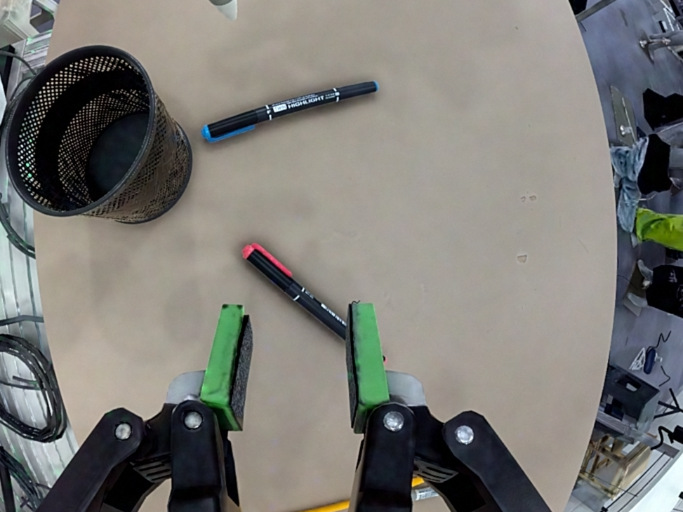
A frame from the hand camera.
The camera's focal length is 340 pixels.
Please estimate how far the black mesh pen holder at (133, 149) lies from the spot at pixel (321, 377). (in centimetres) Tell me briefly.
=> Roughly 21.6 centimetres in a straight line.
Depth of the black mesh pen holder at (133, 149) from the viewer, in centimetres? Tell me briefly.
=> Depth: 19.8 centimetres.
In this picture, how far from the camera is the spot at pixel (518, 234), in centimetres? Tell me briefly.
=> Around 28.5 centimetres.
